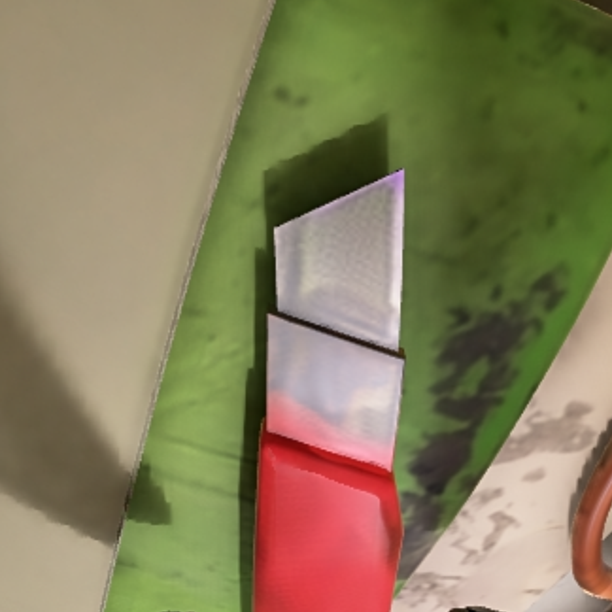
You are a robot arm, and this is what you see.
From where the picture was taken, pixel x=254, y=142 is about eighty-nine millimetres away.
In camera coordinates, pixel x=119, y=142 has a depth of eighty-one millimetres.
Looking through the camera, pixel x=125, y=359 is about ninety-seven millimetres away.
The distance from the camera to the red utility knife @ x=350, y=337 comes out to ninety-four millimetres.
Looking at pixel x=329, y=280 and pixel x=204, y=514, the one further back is pixel x=204, y=514.
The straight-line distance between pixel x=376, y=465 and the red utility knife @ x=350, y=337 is twenty-six millimetres.
